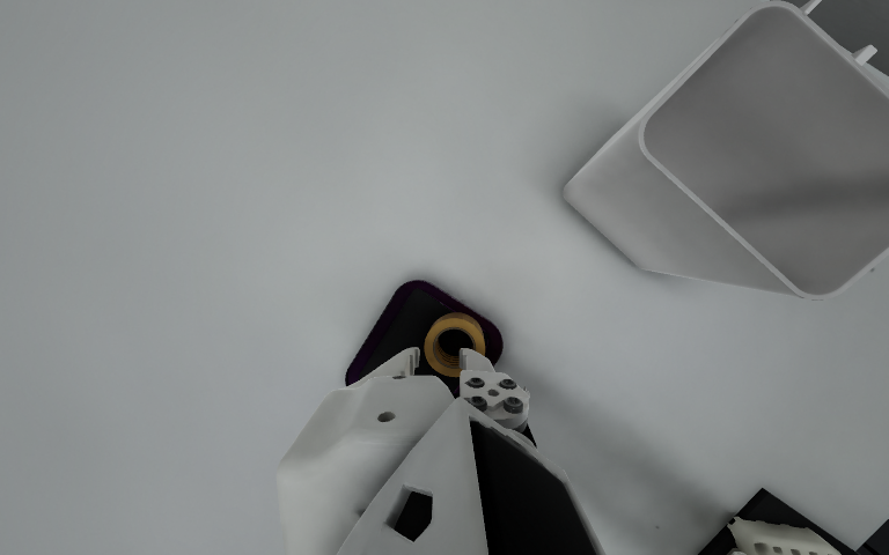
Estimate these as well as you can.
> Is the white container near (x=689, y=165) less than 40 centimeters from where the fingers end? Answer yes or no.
Yes.
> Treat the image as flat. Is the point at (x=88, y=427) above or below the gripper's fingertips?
Below.
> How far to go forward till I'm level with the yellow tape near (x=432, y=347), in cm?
2.8 centimeters.
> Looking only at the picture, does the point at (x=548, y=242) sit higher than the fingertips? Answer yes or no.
Yes.
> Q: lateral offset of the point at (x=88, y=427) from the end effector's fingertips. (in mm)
Left by 315 millimeters.
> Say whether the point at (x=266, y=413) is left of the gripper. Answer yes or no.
Yes.
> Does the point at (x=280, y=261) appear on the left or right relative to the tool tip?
Left.
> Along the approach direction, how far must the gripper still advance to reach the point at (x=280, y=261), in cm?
6.5 centimeters.
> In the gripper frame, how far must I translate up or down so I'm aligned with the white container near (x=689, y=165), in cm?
Up by 10.8 centimeters.
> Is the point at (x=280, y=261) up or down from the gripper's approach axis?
Up.
